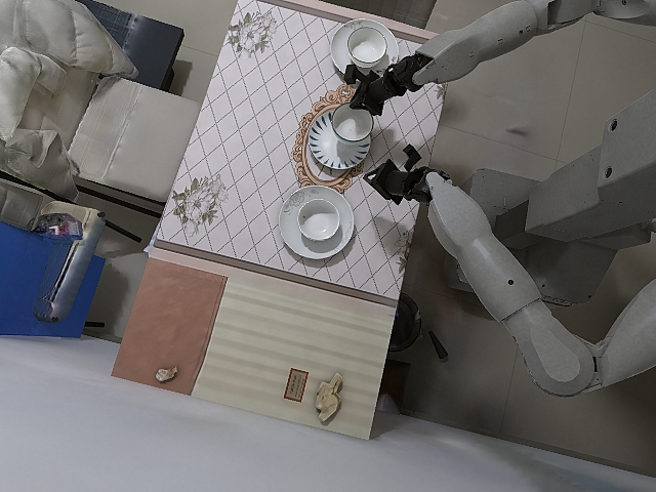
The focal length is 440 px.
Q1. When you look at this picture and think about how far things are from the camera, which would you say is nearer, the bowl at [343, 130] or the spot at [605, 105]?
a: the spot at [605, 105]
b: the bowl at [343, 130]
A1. b

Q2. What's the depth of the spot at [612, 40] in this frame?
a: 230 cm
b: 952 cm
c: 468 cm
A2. a

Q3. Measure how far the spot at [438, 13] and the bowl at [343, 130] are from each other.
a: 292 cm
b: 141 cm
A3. b

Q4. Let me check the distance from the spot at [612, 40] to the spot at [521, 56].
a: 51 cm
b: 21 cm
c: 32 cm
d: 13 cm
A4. a

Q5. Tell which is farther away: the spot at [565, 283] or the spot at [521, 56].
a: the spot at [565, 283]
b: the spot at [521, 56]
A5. b

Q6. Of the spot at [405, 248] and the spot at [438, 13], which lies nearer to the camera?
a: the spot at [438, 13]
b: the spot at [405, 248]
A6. b

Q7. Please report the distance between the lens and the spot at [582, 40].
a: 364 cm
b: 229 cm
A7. b

